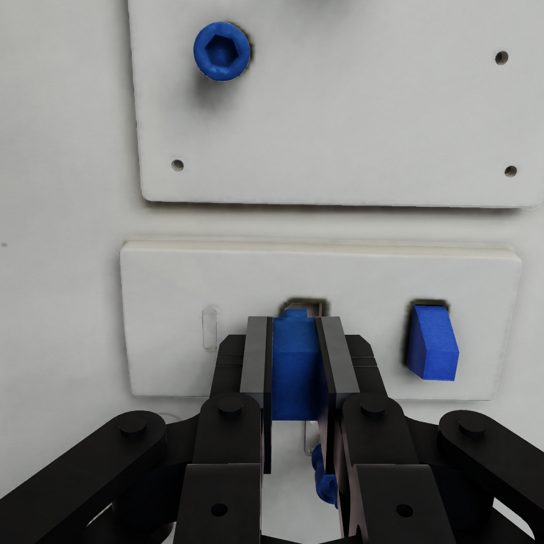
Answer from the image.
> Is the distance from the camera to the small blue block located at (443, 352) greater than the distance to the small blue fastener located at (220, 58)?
Yes
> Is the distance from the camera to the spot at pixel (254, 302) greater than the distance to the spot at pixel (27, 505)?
Yes
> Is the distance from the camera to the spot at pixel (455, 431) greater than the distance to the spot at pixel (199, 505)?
Yes
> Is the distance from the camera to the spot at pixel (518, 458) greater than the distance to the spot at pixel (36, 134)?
No
